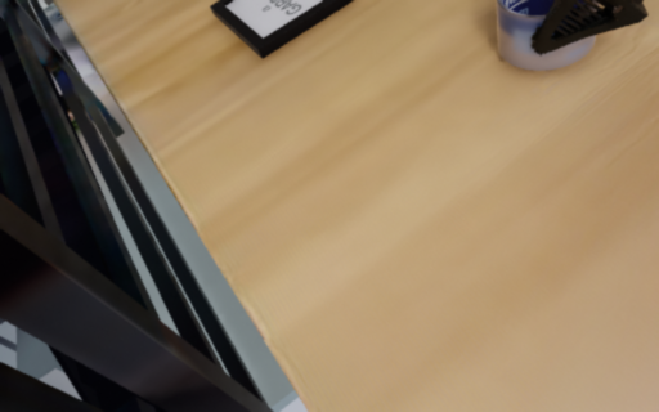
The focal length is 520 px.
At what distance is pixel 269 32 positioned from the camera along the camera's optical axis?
24.22 inches

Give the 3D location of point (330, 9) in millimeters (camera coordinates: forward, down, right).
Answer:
(612, -232, 1)

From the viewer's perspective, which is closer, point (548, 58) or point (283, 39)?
point (548, 58)

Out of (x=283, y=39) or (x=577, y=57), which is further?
(x=283, y=39)

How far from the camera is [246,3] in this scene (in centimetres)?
67.5

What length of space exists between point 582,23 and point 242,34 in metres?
0.378

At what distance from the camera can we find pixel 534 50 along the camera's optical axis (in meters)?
0.440

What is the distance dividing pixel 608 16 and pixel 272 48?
1.145ft

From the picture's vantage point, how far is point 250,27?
2.059 feet

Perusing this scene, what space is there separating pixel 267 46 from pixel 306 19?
5.7 cm

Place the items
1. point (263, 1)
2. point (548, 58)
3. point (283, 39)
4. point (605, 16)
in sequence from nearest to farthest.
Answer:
point (605, 16)
point (548, 58)
point (283, 39)
point (263, 1)

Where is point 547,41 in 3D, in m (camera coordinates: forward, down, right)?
(0.426, -0.135, 0.180)

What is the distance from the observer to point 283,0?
65.1 centimetres

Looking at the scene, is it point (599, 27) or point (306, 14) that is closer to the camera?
point (599, 27)

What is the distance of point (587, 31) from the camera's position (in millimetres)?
409

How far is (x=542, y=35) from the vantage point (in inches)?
16.58

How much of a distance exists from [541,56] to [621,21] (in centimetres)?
6.7

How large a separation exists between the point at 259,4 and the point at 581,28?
40.1cm

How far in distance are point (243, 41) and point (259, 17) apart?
0.038 m

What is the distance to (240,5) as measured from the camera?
0.676 m

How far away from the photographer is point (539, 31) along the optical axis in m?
0.421

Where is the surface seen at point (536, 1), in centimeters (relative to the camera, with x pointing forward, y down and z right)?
(48.9, -19.3, 19.5)

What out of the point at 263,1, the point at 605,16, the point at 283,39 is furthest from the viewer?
the point at 263,1
